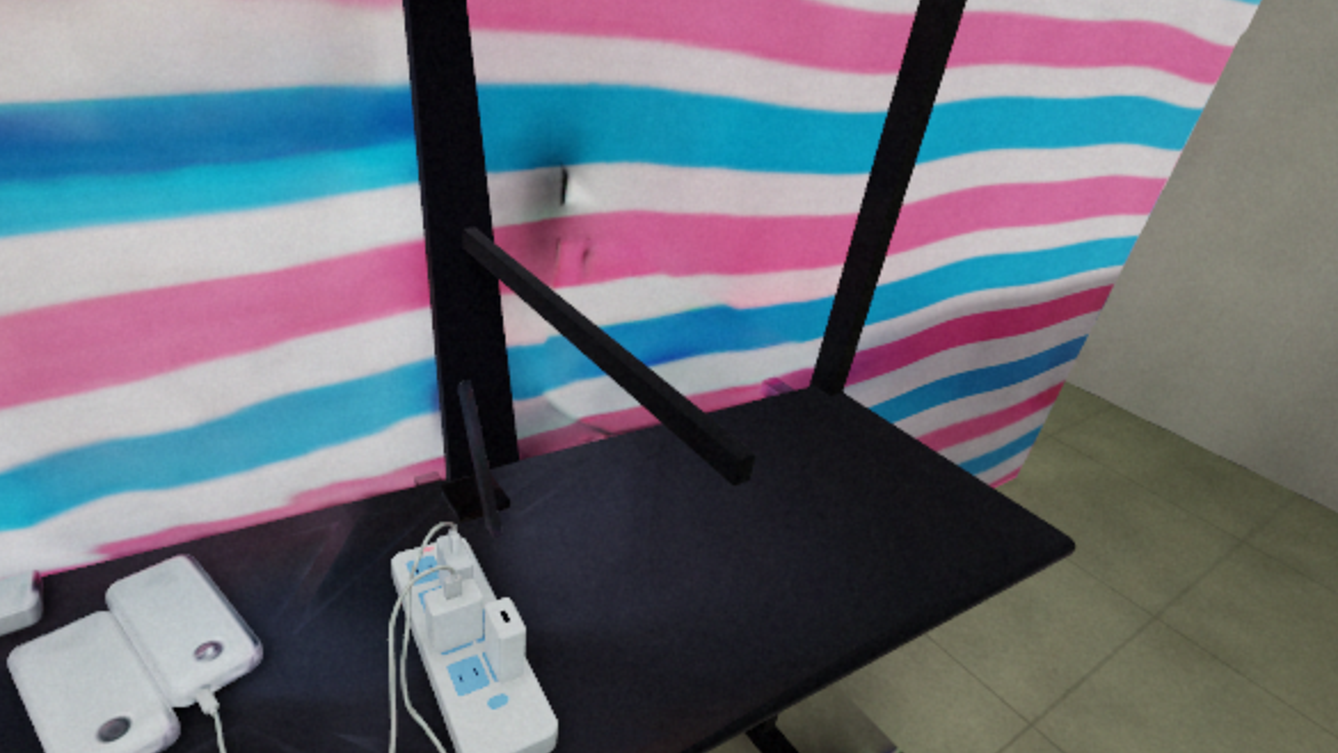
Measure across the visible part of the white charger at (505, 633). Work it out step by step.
Real span ≈ 6.6 cm
Edge pixels: (505, 597), (505, 681)
Span in pixels = 681 - 597 = 84 px
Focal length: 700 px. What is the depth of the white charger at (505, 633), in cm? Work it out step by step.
Distance = focal length · real span / span in pixels = 700 · 6.6 / 84 = 55.0 cm
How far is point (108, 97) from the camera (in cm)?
48.0
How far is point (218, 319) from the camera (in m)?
0.59
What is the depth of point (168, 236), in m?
0.53
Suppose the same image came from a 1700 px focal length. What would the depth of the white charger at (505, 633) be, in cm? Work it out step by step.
Distance = focal length · real span / span in pixels = 1700 · 6.6 / 84 = 133.6 cm
